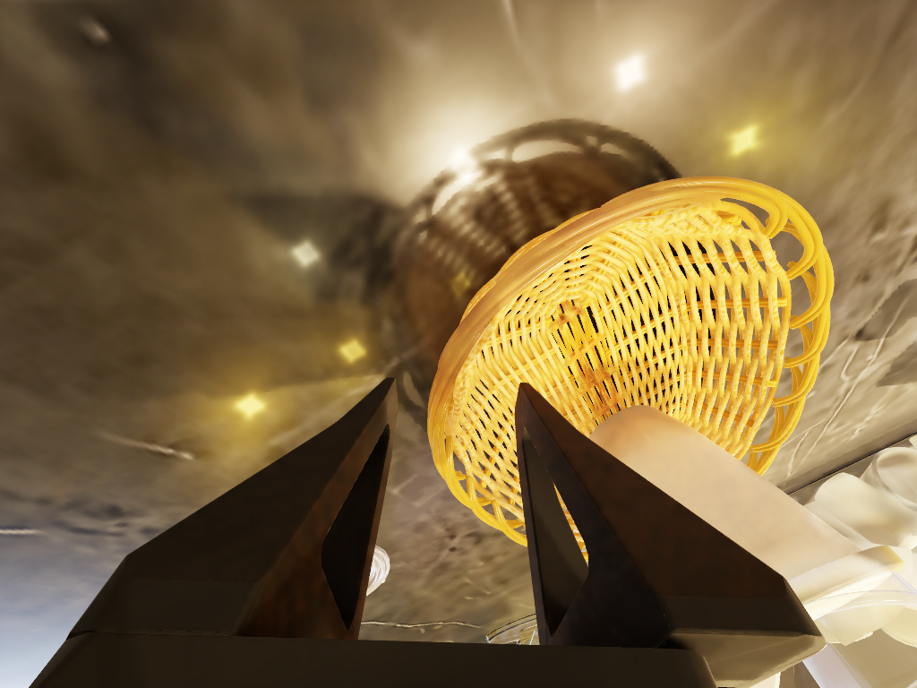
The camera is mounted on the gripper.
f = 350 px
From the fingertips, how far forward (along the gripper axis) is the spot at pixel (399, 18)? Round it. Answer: The spot at pixel (399, 18): 4 centimetres.
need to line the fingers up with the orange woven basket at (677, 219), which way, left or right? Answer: From what I can see, right.
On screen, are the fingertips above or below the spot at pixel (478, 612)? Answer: In the photo, the fingertips are above the spot at pixel (478, 612).
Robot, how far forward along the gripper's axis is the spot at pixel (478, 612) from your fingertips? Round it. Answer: 5 centimetres in the pointing direction.
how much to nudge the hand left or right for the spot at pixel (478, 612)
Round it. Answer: Probably 2 centimetres right.
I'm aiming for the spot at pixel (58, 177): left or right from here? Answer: Pretty sure it's left.
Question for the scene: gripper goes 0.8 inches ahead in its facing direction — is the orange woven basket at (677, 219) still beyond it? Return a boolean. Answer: False
